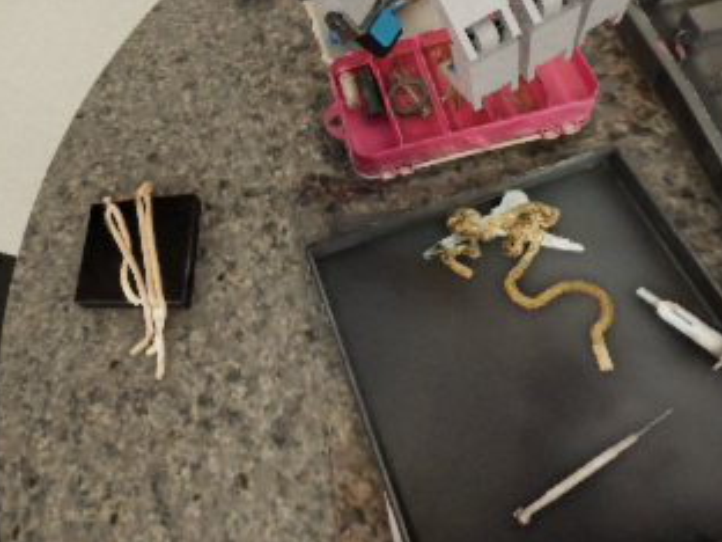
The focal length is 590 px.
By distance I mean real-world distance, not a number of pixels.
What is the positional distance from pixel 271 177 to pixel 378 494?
0.764ft

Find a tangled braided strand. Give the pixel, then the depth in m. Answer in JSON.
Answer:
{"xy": [524, 216], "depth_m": 0.434}

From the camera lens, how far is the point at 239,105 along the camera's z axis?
490 millimetres

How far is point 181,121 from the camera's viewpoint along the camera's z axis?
48.8 centimetres

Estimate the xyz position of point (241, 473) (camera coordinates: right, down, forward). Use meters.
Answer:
(-0.081, 0.127, 0.399)

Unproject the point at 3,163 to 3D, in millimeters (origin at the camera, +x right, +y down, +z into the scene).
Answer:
(-919, -274, 1343)

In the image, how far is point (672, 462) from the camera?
1.301ft

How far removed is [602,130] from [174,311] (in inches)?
13.39

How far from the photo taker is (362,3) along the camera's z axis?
38.5 cm

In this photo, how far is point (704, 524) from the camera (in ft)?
1.270

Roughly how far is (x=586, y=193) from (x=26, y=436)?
0.432m

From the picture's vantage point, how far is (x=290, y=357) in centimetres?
42.1

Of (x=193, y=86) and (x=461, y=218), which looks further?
(x=193, y=86)

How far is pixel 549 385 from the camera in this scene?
0.410 meters

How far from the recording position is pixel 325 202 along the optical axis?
45.7 centimetres

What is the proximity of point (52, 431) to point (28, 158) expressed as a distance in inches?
46.94

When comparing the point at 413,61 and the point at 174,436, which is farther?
the point at 413,61

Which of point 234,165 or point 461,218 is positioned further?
point 234,165
